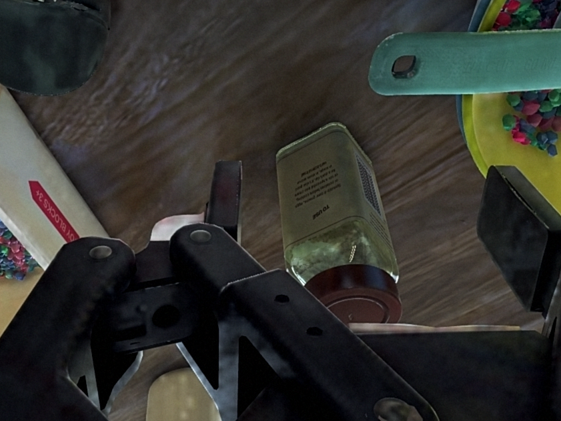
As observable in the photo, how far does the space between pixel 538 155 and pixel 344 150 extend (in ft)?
0.295

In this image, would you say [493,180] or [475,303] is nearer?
[493,180]

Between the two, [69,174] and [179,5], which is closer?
[179,5]

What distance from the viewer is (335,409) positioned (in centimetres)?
7.6

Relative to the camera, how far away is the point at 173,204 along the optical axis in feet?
1.189

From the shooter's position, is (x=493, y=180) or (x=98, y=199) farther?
(x=98, y=199)

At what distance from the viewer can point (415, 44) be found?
0.195m

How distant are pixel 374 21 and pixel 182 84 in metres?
0.097

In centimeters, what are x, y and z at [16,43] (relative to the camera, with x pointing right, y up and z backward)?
(-9.9, 6.3, -22.8)

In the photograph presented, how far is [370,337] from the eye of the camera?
0.098m

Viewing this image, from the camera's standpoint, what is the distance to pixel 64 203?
0.329 m

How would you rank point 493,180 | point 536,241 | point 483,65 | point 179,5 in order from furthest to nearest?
1. point 179,5
2. point 483,65
3. point 493,180
4. point 536,241

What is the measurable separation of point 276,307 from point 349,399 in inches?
0.81

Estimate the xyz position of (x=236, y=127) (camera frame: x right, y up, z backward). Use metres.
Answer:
(-0.023, 0.044, -0.324)

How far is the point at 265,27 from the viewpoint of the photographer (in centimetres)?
28.4

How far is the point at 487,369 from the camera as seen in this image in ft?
0.302

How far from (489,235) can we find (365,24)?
0.509 ft

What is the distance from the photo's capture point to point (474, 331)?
10.1 centimetres

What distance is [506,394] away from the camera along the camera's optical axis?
87 mm

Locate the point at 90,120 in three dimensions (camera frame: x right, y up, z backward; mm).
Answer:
(-98, 47, -315)

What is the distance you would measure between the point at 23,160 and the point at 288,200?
0.131 meters

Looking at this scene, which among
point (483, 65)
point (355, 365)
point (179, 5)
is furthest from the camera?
point (179, 5)

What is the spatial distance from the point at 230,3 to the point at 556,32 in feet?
0.448
